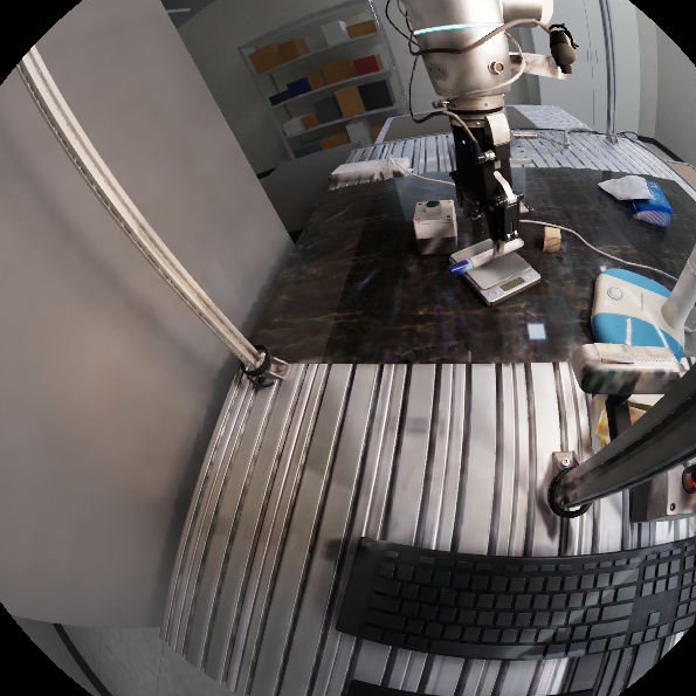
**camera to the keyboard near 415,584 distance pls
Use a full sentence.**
The range from the camera to the keyboard near 415,584 is 0.231 metres.

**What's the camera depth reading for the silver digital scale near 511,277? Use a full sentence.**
From the lens, the silver digital scale near 511,277 is about 0.410 metres away.

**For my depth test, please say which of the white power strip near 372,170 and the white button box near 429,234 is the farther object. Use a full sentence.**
Of the white power strip near 372,170 and the white button box near 429,234, the camera is farther from the white power strip.

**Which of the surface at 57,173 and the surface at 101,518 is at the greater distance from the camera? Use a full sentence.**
Between the surface at 101,518 and the surface at 57,173, the one that lies farther from the camera is the surface at 101,518.

